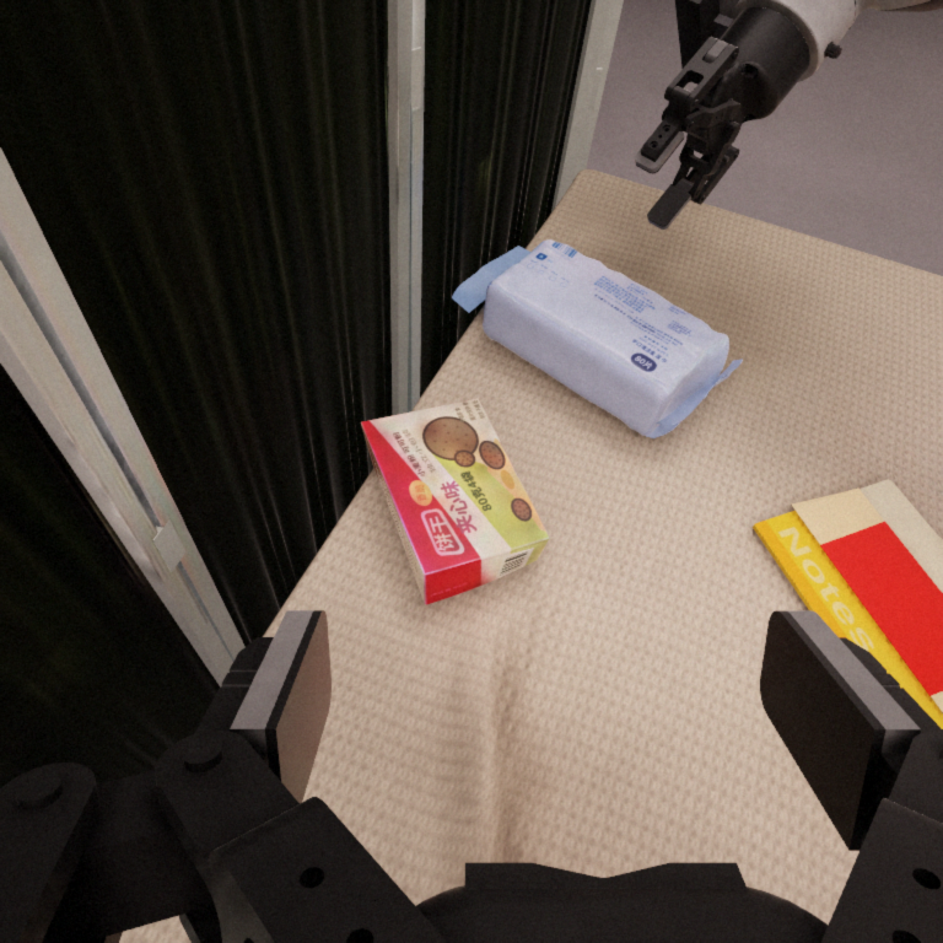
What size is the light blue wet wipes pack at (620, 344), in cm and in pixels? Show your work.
True size ≈ 25.3 cm
Endpoints: (490, 261), (704, 398)
Size in pixels = √((704 − 490)² + (398 − 261)²) = 254 px
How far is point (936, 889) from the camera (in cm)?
7.2
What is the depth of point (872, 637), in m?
0.558
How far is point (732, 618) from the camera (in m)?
0.568
